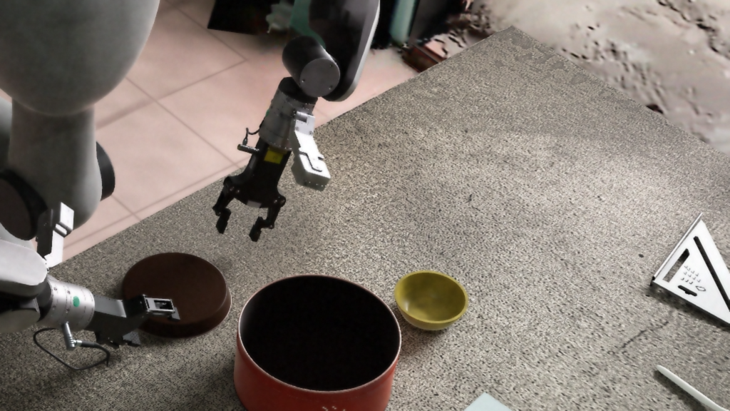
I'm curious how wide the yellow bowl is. 0.10m
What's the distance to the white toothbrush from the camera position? 2.04m
